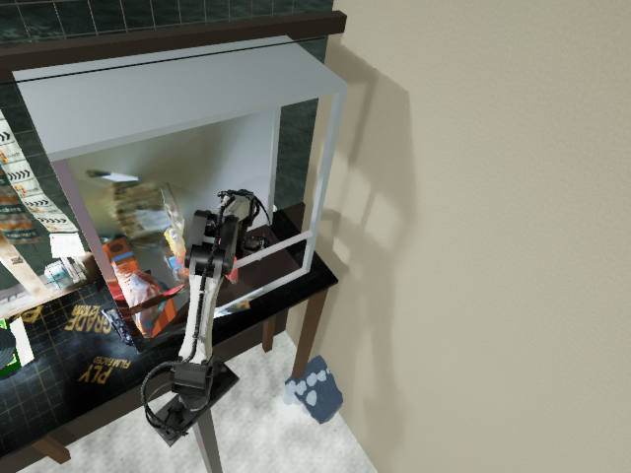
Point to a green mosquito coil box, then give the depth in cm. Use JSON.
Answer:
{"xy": [24, 350], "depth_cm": 96.6}

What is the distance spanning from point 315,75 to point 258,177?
448 mm

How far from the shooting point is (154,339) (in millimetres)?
1018

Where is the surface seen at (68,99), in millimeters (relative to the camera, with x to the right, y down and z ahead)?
(-390, -217, 621)

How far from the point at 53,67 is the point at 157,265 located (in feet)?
2.063

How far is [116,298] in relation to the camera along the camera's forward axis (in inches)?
31.75

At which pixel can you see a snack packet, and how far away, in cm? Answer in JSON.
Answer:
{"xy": [179, 255], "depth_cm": 98.7}

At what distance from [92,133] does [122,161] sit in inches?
12.56

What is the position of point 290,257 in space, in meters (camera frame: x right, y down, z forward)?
(-0.081, 0.068, 1.270)

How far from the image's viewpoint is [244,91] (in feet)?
2.321

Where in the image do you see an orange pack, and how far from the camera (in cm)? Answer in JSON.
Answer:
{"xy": [120, 254], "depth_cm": 98.0}

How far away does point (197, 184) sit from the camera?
1.050 metres

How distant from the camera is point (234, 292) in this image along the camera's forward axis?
1.158 meters

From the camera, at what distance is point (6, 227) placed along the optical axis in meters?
0.814

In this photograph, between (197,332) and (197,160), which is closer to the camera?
(197,332)

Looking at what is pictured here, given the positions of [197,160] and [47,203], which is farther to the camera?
[197,160]

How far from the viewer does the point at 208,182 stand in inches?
42.04

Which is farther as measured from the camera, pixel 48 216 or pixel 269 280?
pixel 269 280

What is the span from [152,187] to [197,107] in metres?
0.391

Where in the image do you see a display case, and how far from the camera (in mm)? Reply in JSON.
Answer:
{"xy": [98, 158], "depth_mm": 837}

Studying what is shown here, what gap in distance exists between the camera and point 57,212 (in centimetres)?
84.7
